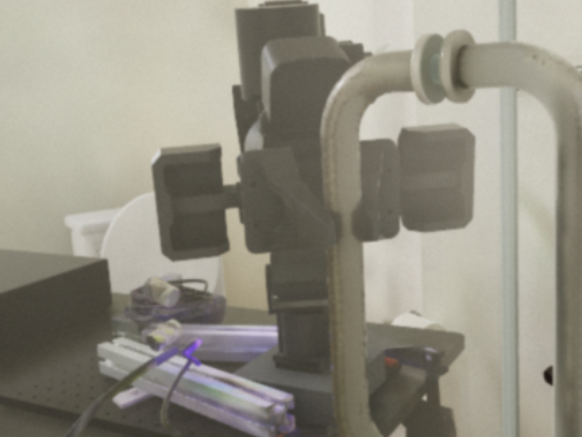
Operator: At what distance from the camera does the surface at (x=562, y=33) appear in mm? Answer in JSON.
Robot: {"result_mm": 1337}
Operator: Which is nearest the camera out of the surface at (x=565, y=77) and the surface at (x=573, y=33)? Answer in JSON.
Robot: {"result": "surface at (x=565, y=77)"}
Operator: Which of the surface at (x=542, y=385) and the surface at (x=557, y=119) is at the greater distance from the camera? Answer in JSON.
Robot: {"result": "surface at (x=542, y=385)"}
